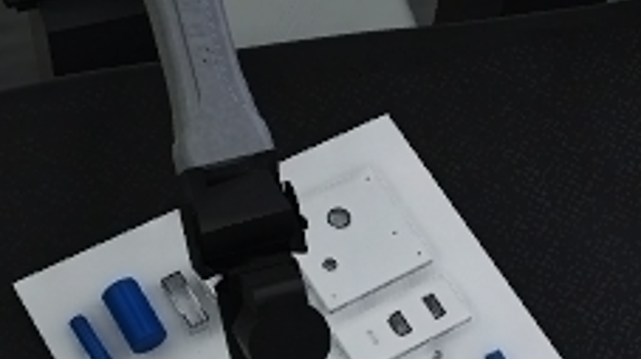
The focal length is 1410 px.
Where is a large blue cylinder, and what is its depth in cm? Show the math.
Location: (128, 303)
Edges: (115, 283), (152, 347)
Apparent span = √((152 − 115)² + (347 − 283)²) = 74 px
Real span ≈ 6.3 cm
Distance from the camera = focal length × real span ÷ apparent span = 1410 × 6.3 ÷ 74 = 120.0 cm
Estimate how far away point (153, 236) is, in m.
1.253
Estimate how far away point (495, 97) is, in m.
1.373
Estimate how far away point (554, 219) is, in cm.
132.0
